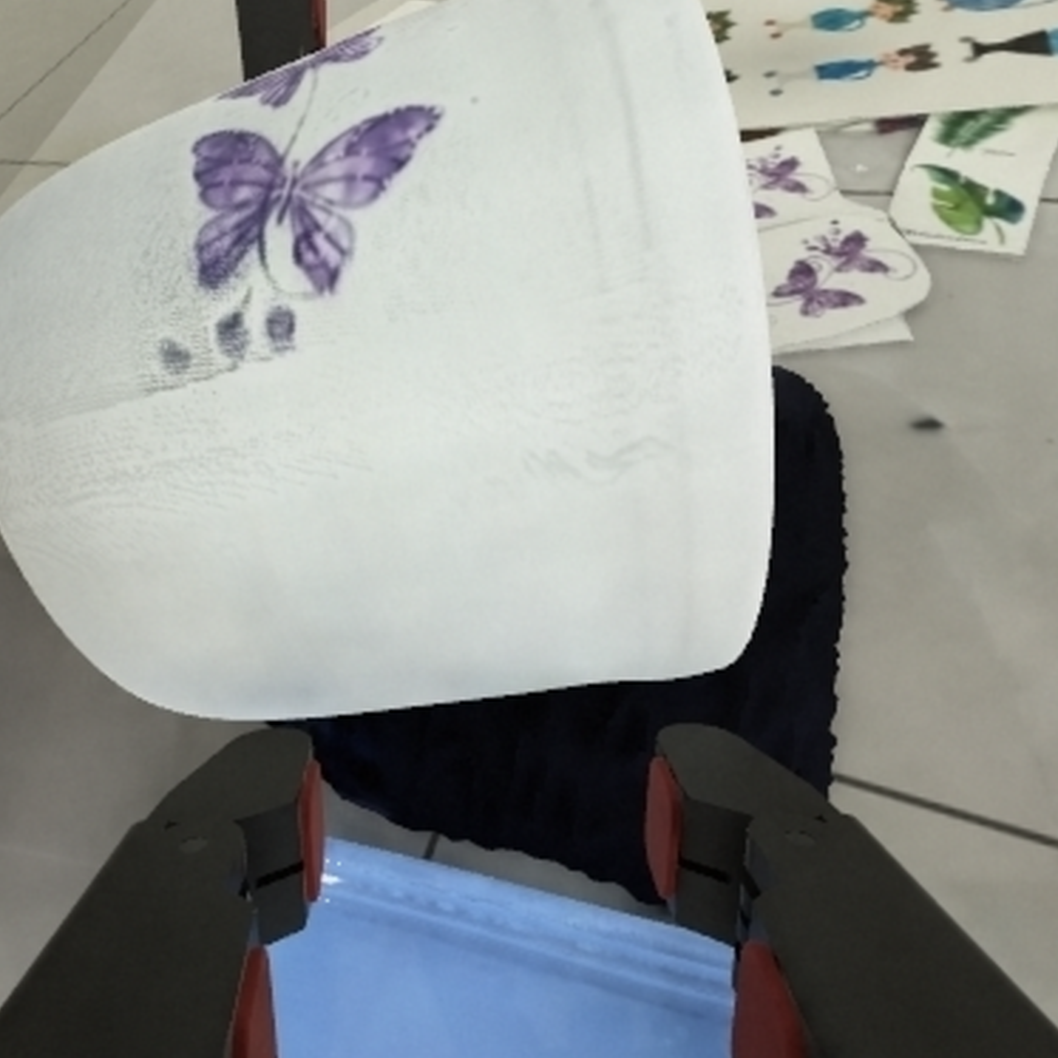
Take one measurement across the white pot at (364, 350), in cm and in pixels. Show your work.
Real span: about 18.4 cm
Edge pixels: (324, 48), (406, 705)
Span in the image = sqrt((406 - 324)^2 + (705 - 48)^2) = 662 px
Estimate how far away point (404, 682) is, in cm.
21.5
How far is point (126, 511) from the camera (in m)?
0.18
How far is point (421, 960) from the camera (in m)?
0.28
